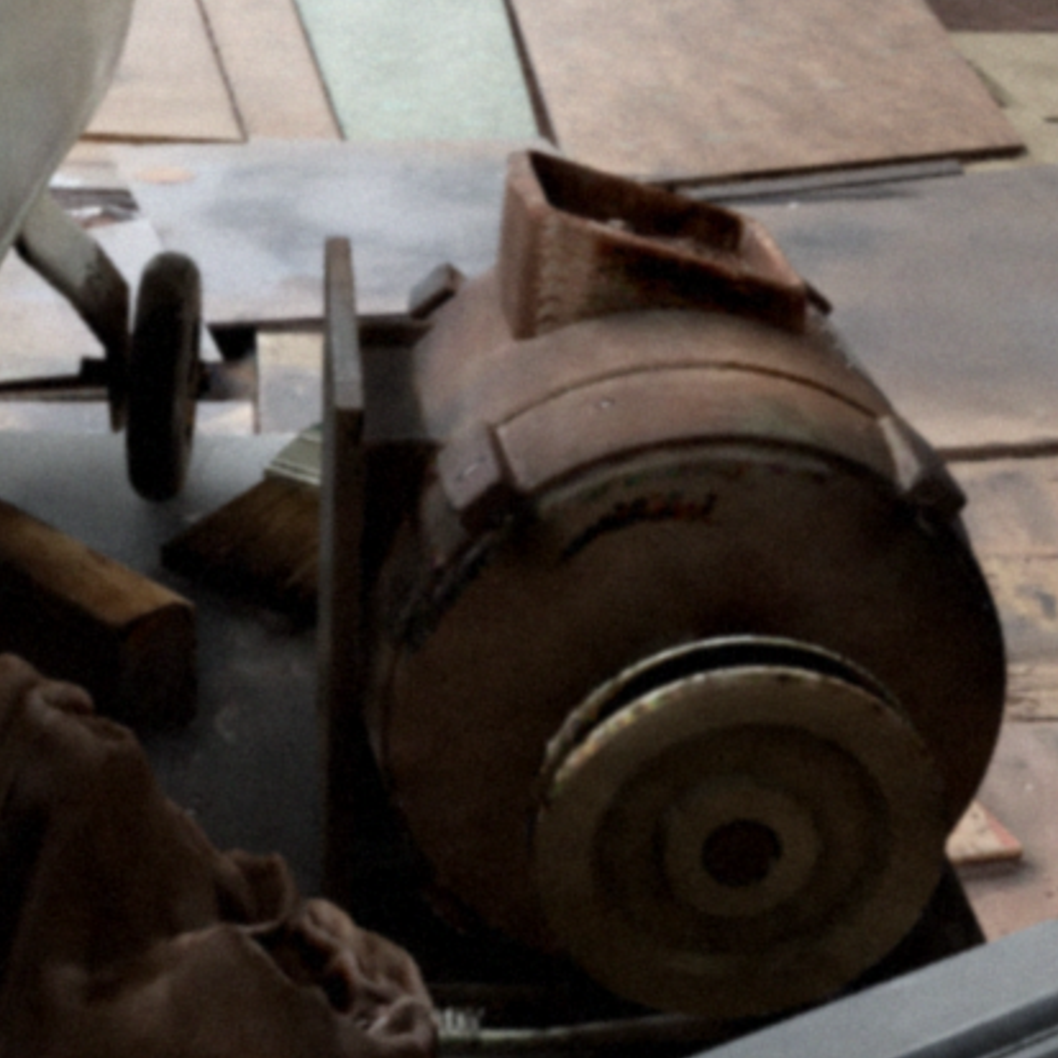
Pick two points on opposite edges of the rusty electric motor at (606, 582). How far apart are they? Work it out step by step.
Actual size ≈ 17.9 cm
Opposite edges: (318, 577), (990, 590)
Apparent size = √((990 - 318)² + (590 - 577)²) = 672 px
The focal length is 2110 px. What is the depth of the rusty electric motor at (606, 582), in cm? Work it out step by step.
Distance from the camera = focal length × actual size / apparent size = 2110 × 17.9 / 672 = 56.2 cm
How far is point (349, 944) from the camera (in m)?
0.521
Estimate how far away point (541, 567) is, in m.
0.546
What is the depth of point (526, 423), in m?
0.568
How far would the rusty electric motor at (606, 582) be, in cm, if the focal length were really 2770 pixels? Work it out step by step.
Distance from the camera = focal length × actual size / apparent size = 2770 × 17.9 / 672 = 73.8 cm
